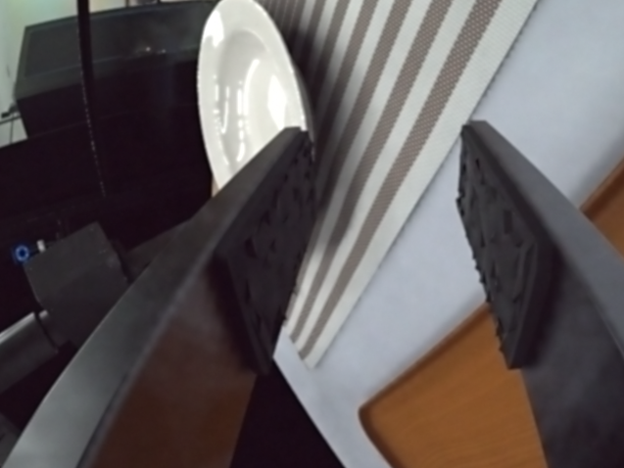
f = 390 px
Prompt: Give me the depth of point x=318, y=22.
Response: 8.9 in.

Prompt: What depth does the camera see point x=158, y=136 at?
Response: 55.0 in.

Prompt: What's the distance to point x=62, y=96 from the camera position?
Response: 46.9 in.

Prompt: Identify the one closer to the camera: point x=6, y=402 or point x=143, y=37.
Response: Point x=6, y=402.

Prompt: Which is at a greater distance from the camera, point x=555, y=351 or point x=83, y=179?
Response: Point x=83, y=179.

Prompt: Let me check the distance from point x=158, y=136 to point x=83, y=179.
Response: 13.6 in.

